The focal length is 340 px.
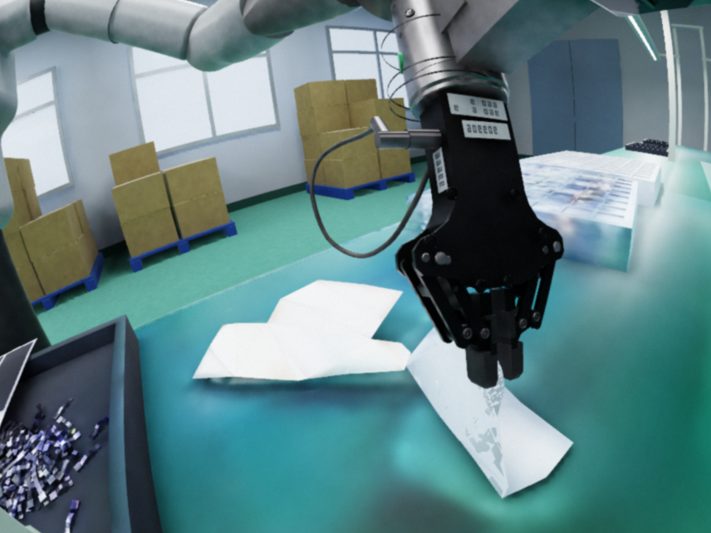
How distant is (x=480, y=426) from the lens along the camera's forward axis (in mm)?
169

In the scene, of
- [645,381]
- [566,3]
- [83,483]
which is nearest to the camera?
[566,3]

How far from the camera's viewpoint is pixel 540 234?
0.491 ft

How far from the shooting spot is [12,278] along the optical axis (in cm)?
33.3

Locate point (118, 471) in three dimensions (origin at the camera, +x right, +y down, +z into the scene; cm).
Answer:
(-14.5, 12.2, 14.4)

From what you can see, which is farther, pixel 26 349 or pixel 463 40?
pixel 26 349

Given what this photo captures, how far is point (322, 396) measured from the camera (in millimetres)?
248

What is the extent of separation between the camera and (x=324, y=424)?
8.71 inches

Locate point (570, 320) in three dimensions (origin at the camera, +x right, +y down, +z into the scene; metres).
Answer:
(0.206, 0.051, 0.278)

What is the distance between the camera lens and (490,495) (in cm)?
15.0

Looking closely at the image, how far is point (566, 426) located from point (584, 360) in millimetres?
74

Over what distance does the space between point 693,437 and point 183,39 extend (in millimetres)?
640

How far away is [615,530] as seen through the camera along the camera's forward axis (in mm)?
102

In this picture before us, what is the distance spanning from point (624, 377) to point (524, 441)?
0.368 ft

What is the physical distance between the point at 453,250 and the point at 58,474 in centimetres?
30.8

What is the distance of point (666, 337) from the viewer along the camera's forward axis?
217mm

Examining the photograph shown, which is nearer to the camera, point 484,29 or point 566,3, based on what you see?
point 566,3
